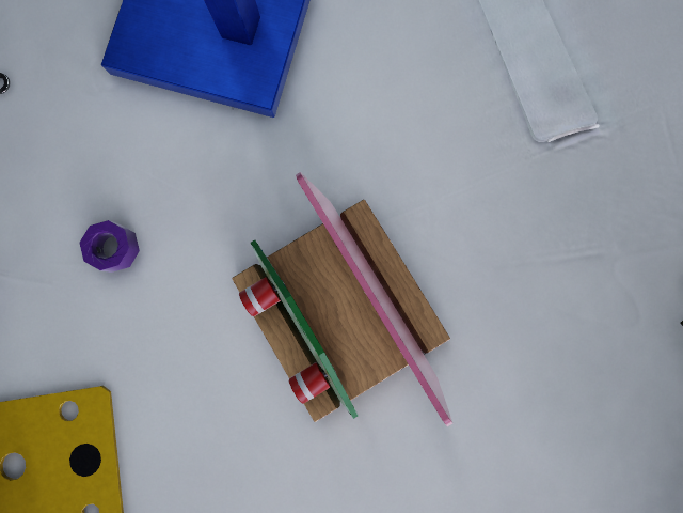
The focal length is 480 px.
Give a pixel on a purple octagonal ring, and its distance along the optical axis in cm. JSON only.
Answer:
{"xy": [125, 252], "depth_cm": 39.5}

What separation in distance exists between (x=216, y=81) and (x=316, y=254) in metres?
0.174

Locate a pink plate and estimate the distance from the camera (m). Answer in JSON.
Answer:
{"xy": [434, 394], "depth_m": 0.268}

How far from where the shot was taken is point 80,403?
0.399m

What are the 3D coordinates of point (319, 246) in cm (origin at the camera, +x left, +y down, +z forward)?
(1.7, -0.8, 38.3)

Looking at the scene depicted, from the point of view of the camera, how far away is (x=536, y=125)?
418 millimetres

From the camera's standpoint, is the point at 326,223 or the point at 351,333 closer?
the point at 326,223

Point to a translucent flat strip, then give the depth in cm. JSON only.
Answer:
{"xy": [518, 37], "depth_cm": 42.9}

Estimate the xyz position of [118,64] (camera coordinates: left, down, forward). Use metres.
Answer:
(0.192, -0.165, 0.414)

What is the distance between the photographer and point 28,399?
400 millimetres

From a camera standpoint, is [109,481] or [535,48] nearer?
[109,481]

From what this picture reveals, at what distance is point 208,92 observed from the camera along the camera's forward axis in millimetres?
411

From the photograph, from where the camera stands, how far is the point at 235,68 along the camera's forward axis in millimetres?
412

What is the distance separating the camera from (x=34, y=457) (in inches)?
15.56

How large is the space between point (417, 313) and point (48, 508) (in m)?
0.338

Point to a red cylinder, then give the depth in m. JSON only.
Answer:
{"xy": [302, 386], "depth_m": 0.339}

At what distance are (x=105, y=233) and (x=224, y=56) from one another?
18.1 cm

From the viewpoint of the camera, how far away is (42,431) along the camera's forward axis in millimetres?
397

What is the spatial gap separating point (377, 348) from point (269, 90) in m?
0.234

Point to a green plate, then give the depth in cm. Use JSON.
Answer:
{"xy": [332, 378], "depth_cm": 27.8}

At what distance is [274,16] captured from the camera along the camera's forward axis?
417mm

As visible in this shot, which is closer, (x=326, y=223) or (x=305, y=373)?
(x=326, y=223)
